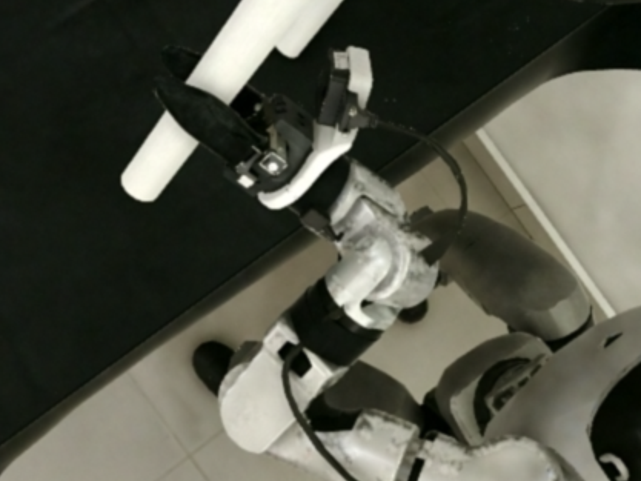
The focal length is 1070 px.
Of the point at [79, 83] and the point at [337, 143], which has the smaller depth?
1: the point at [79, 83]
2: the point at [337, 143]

2

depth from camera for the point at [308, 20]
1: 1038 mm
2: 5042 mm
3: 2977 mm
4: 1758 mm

1

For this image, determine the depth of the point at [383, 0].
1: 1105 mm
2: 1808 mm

1

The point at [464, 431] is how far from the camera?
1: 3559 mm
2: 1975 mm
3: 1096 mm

3

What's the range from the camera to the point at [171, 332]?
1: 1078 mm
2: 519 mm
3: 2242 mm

1

